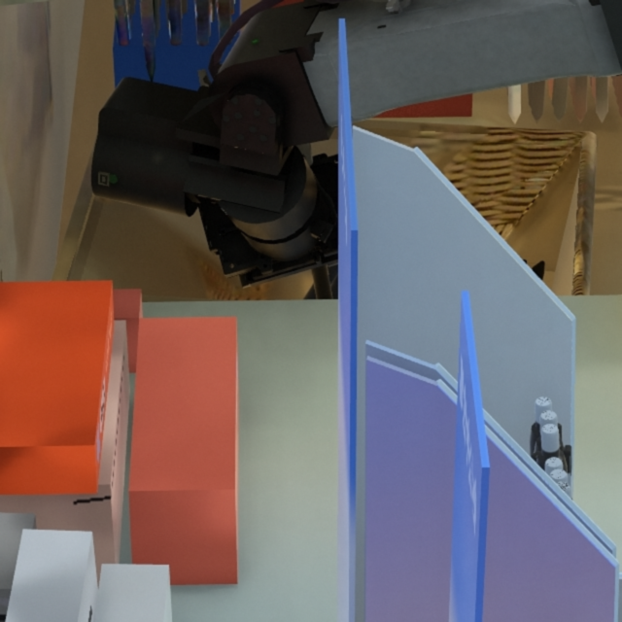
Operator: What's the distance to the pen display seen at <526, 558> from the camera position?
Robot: ~0.79 m.
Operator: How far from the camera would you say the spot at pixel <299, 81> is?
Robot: ~1.39 m.
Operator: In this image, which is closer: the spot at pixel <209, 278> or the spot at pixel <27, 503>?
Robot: The spot at pixel <27, 503>.
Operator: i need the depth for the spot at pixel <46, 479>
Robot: ~1.20 m.
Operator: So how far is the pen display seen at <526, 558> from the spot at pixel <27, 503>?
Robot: ~0.47 m.
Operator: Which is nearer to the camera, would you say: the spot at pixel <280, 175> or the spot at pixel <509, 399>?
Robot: The spot at pixel <509, 399>.
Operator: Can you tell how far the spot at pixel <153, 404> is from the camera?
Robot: ~1.27 m.
